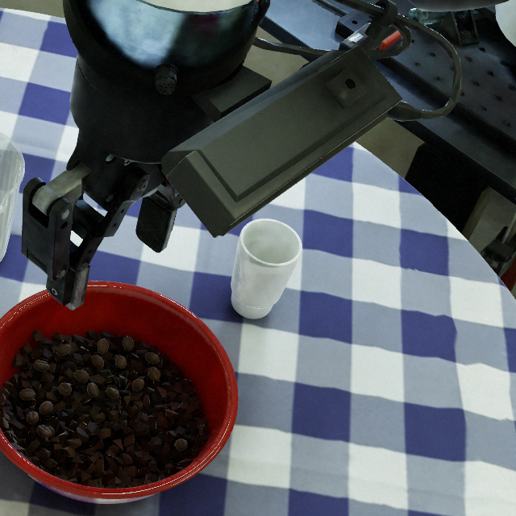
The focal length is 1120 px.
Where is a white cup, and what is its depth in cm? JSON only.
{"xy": [259, 291], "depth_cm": 79.1}
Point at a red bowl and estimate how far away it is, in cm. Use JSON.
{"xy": [102, 311], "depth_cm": 75.4}
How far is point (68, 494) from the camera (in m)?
0.66
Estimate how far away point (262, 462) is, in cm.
74.4
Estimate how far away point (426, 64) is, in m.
1.04
